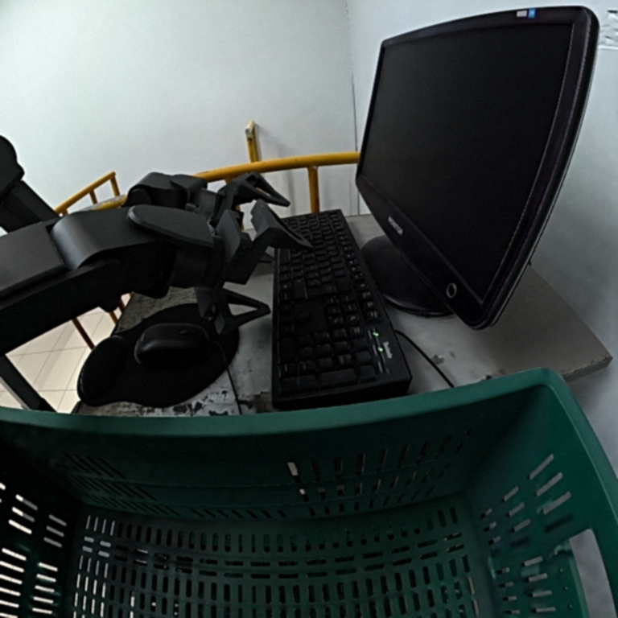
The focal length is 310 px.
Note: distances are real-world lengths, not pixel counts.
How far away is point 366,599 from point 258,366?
0.314 m

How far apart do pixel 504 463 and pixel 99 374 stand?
0.482 m

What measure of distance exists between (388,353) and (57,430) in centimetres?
32.4

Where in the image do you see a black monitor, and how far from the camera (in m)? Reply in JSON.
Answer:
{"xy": [460, 187], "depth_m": 0.278}

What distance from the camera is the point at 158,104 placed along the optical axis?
1380mm

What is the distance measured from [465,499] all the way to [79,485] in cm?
50.3

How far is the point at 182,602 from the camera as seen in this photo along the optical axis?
238mm

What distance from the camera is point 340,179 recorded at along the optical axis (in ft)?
5.998

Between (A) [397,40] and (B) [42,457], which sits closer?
(B) [42,457]

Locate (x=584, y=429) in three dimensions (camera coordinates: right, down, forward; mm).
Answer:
(189, 83, 142)

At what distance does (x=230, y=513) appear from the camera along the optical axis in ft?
0.992

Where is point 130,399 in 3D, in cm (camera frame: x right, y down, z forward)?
(-21.5, 10.9, 32.2)

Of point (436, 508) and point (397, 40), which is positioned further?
point (397, 40)

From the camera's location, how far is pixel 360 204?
188.9cm

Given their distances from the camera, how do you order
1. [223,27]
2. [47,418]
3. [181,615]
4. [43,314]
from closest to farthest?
[43,314]
[47,418]
[181,615]
[223,27]

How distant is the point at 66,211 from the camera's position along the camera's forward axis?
0.780 meters

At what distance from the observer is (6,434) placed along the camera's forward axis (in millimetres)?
208

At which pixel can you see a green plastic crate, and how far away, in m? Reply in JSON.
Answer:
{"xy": [192, 471], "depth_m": 0.216}

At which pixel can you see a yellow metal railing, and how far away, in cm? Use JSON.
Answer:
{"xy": [341, 157], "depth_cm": 61.3}

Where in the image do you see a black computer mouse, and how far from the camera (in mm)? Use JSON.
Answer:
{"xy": [158, 348], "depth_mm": 343}

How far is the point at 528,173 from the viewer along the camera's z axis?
18.7 cm

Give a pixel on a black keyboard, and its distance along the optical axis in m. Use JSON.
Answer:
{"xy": [332, 329], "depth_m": 0.350}
